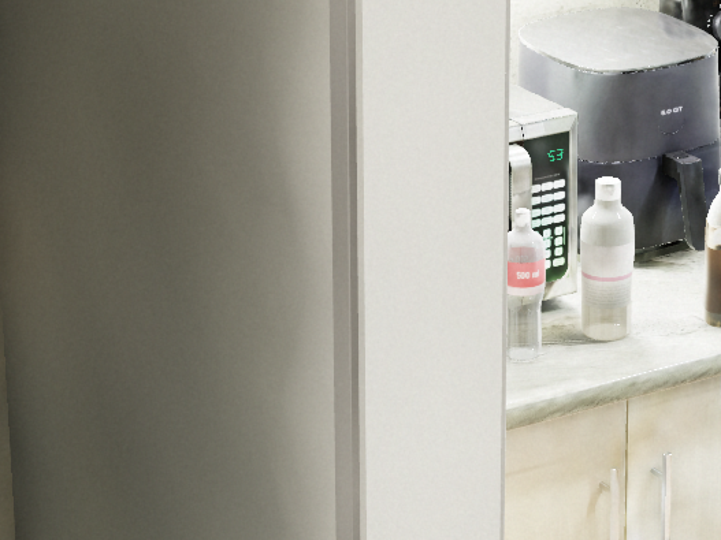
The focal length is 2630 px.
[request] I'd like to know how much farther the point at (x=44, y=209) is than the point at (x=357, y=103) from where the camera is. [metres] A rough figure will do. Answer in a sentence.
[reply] The range offset of the point at (x=44, y=209) beyond the point at (x=357, y=103) is 0.8m.
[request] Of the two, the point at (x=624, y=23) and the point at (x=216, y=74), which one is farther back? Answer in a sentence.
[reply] Comparing the point at (x=216, y=74) and the point at (x=624, y=23), the more distant object is the point at (x=624, y=23).
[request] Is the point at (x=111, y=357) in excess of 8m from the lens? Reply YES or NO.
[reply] NO
